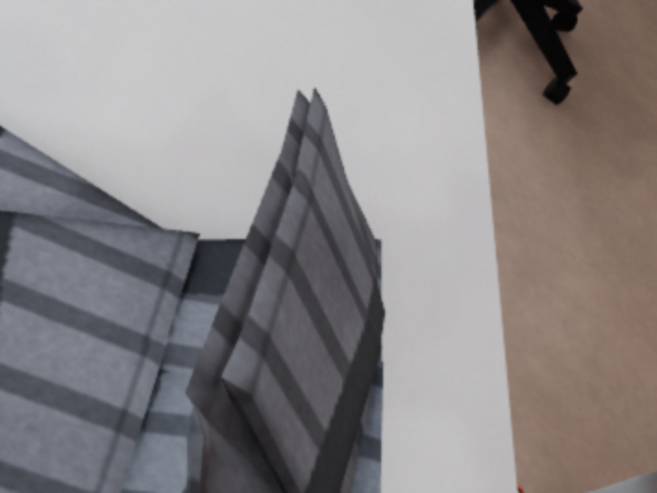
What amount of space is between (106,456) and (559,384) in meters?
1.406

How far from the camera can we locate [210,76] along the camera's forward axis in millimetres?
315

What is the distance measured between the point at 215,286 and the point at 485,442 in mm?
124

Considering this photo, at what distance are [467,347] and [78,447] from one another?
0.173 metres

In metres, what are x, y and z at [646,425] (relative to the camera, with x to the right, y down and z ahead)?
(0.648, 0.375, 1.542)

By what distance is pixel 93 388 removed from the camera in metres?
0.198

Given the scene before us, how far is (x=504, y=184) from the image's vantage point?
1.754 m

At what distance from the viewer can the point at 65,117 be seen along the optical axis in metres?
0.264

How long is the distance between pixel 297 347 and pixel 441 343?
0.147m

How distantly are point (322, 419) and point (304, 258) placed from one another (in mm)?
39

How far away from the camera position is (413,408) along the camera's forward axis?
273mm

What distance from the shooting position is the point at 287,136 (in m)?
0.200

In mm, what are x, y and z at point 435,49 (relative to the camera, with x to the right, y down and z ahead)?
(57, -107, 417)

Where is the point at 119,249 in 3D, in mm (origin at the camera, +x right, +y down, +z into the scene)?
(-69, 1, 228)

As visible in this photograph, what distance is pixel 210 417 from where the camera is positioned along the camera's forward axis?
0.134 meters

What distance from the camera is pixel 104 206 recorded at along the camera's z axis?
9.44 inches

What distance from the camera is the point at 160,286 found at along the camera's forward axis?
228 mm
